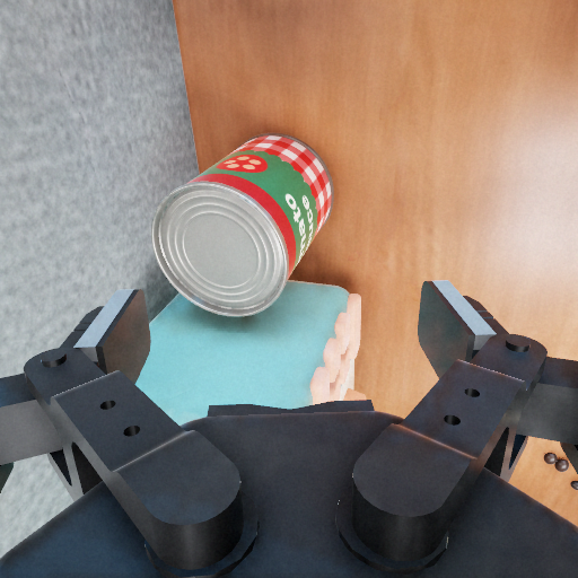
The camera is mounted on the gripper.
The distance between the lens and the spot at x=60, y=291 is 20.0 cm.
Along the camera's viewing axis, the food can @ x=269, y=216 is 19.6 cm out.
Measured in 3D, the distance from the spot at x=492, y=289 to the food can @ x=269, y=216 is 14.7 cm.
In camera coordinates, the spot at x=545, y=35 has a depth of 20.2 cm.
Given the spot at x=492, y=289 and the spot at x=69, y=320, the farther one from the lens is the spot at x=492, y=289.
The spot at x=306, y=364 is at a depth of 22.1 cm.
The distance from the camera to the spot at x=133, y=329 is 13.4 cm.
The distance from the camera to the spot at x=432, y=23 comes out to 21.3 cm.
